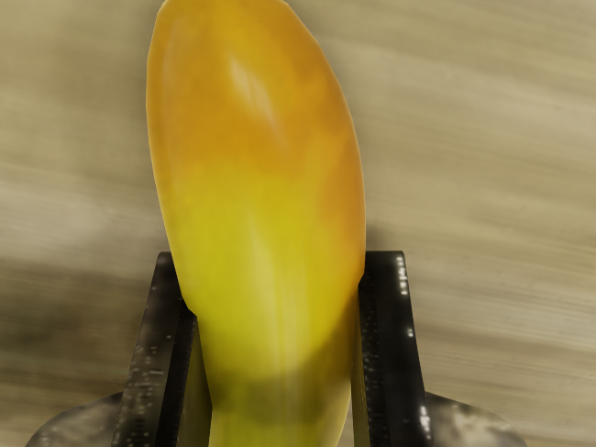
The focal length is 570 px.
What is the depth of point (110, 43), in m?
0.084
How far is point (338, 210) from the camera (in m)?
0.068
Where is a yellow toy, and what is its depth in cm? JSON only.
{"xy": [224, 57], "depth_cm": 5.4}
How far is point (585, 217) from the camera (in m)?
0.106
